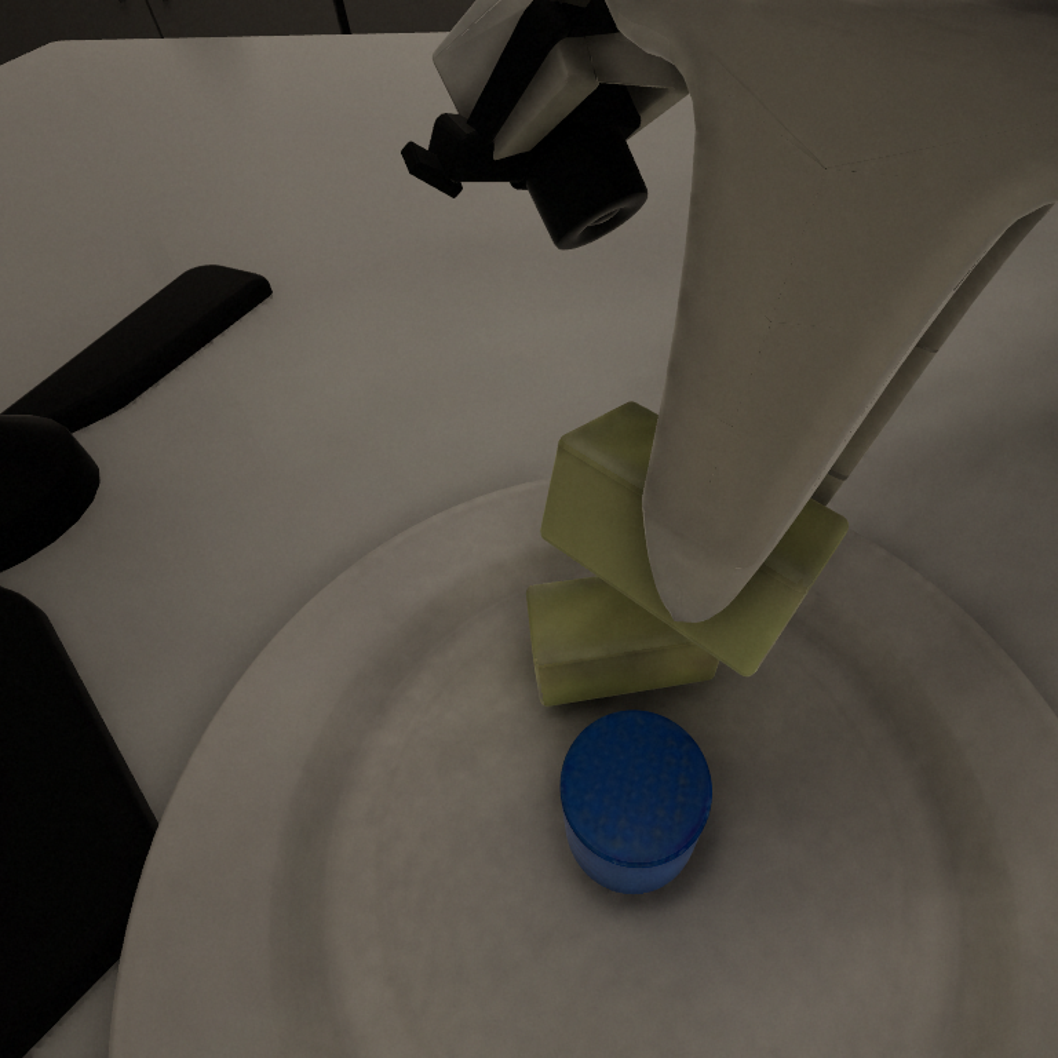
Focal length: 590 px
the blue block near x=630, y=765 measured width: 25 mm.
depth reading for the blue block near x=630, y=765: 101 mm.
